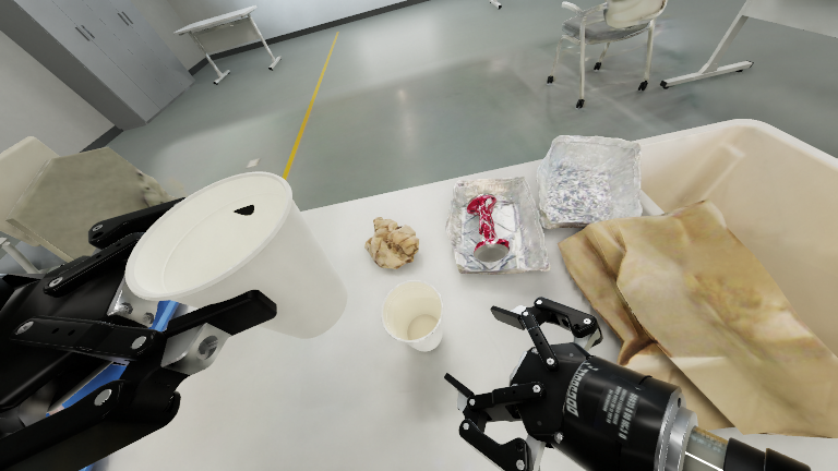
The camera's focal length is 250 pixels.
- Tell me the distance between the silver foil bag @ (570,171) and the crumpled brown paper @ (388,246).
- Around 41.8 cm.
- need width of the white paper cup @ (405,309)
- Around 7.9 cm.
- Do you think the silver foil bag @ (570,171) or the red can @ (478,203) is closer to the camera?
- The red can.
